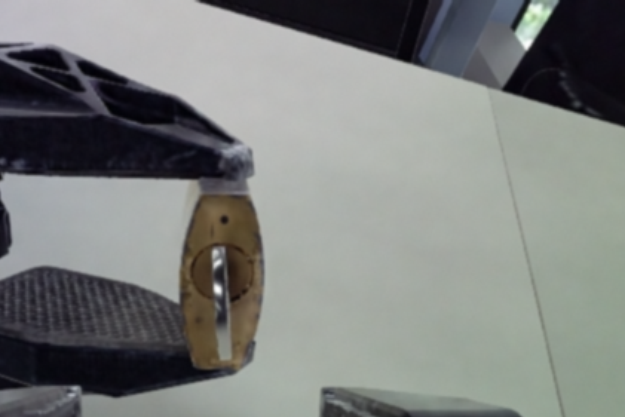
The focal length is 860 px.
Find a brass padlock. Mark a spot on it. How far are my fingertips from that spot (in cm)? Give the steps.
Where the fingertips would meet: at (200, 410), depth ≈ 8.3 cm
Brass padlock: at (230, 253), depth ≈ 11.1 cm
Forward = object depth - fingertip depth = 11.1 - 8.3 = 2.8 cm
Right of the fingertips ≈ 0.4 cm
Down from the fingertips ≈ -1.6 cm
Straight-line distance = √(forward² + right² + down²) = √(2.8² + 0.4² + (-1.6)²) = 3.2 cm
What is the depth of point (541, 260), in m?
0.446
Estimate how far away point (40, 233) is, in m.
0.371
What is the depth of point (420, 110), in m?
0.541
